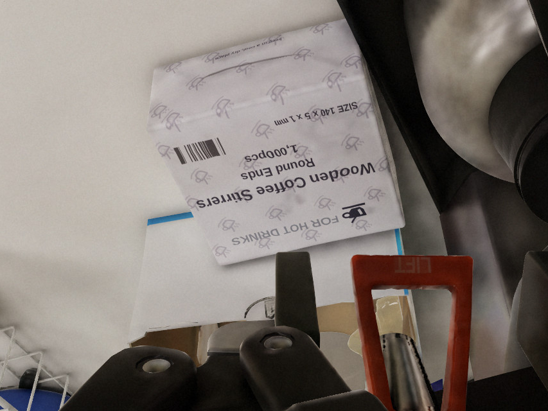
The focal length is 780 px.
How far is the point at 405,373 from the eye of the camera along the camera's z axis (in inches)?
7.35

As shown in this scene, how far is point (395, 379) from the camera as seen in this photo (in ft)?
0.608

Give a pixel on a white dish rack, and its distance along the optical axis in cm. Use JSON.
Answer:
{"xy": [29, 376], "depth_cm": 80.7}

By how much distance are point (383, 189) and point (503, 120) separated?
0.517 ft

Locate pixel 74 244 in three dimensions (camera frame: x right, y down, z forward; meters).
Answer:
(-0.173, 0.034, 0.677)

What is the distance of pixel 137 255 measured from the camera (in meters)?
0.687

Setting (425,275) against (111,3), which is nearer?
(425,275)

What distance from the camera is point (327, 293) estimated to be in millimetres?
552

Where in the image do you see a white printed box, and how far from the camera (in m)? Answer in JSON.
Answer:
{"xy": [254, 170], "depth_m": 0.525}

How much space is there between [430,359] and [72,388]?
0.382 meters

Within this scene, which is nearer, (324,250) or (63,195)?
(324,250)

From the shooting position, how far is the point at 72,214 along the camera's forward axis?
0.650 meters

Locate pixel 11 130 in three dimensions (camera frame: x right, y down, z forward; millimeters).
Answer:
(-197, -56, 587)

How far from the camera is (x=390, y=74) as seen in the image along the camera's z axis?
53.5 cm

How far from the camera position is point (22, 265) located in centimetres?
69.6

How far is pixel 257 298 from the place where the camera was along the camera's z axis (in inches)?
22.36

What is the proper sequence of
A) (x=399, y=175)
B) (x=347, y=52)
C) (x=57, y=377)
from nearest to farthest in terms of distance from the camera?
1. (x=347, y=52)
2. (x=399, y=175)
3. (x=57, y=377)

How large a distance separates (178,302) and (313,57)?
0.212 m

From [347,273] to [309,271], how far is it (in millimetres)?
412
